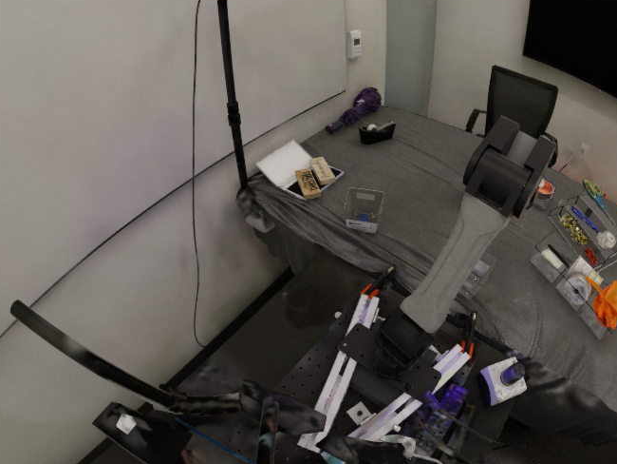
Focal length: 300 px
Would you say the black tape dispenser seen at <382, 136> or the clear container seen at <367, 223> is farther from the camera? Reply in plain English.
My answer is the black tape dispenser.
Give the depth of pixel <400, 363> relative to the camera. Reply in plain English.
It's 43.9 cm away.
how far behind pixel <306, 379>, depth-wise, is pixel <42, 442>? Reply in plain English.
That's about 8.4 cm.
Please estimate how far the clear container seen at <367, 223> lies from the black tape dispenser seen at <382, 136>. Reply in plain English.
~51.9 cm
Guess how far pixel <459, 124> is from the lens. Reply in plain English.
I'd estimate 229.3 cm.
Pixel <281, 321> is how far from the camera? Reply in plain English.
It's about 65.5 cm away.
